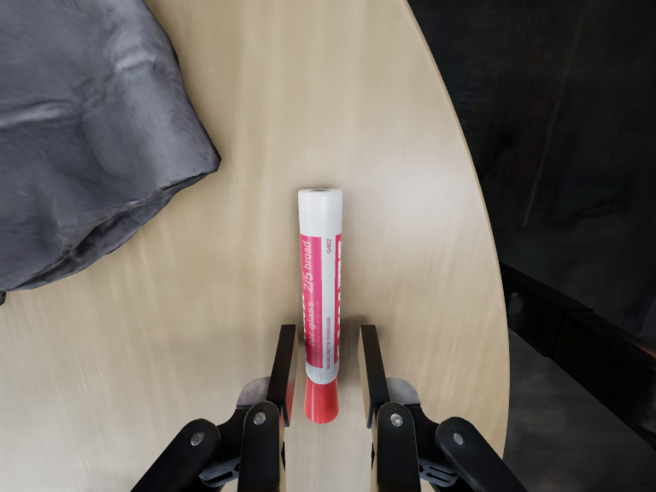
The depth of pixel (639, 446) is 1151 millimeters.
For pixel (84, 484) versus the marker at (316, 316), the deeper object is pixel (84, 484).
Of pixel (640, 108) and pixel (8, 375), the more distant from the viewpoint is pixel (640, 108).
